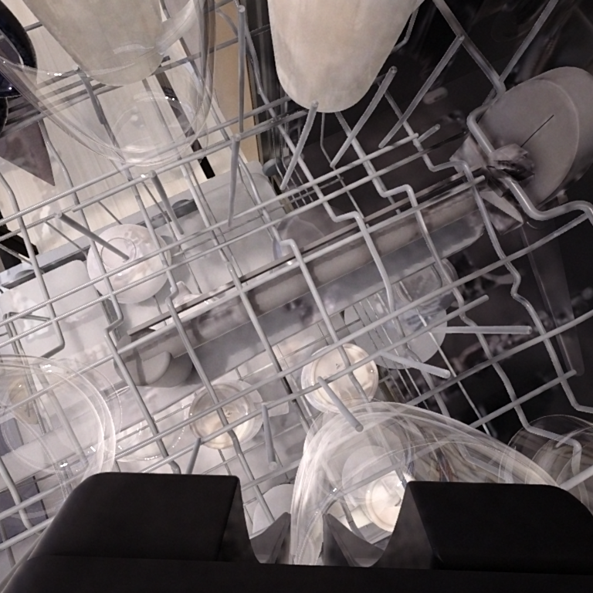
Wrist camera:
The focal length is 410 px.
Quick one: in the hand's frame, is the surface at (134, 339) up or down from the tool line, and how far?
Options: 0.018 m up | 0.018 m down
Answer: 0.018 m up
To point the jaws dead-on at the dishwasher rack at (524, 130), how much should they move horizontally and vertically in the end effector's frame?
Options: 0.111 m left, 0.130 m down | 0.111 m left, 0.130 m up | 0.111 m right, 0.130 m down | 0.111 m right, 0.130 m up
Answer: 0.111 m right, 0.130 m up
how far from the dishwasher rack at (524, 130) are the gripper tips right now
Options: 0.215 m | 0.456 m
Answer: 0.215 m
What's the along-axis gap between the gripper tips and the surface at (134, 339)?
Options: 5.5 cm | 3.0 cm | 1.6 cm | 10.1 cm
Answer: 10.1 cm
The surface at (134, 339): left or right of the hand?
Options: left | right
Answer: left
